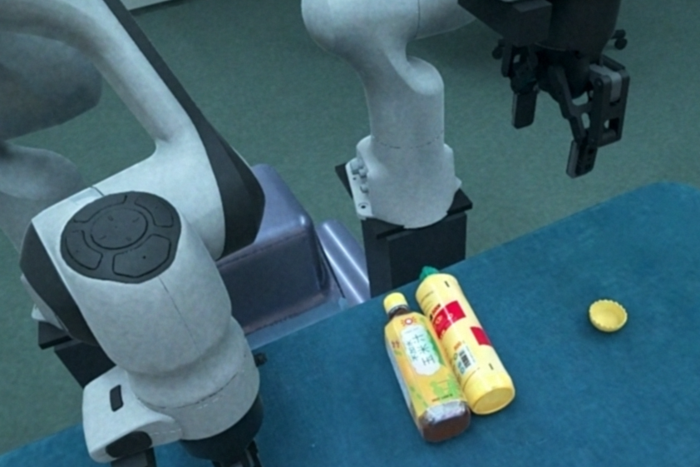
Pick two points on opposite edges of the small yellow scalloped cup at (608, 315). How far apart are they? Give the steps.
Physical size ≈ 4.8 cm
Endpoints: (589, 315), (626, 315)
Apparent size = 626 - 589 = 37 px
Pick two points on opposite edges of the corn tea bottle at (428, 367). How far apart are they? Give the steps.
Physical size ≈ 6.7 cm
Endpoints: (399, 381), (447, 359)
Apparent size = √((447 - 399)² + (381 - 359)²) = 53 px
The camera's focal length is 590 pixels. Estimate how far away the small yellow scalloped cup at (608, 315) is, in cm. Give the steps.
Depth = focal length × physical size / apparent size = 590 × 4.8 / 37 = 76.5 cm
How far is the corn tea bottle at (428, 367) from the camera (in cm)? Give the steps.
Depth = focal length × physical size / apparent size = 590 × 6.7 / 53 = 74.6 cm
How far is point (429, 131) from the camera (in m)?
0.849
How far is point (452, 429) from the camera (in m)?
0.680
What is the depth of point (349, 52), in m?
0.736
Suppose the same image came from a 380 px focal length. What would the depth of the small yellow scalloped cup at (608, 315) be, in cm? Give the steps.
Depth = focal length × physical size / apparent size = 380 × 4.8 / 37 = 49.3 cm
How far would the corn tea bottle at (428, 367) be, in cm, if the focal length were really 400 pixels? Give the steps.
Depth = focal length × physical size / apparent size = 400 × 6.7 / 53 = 50.6 cm
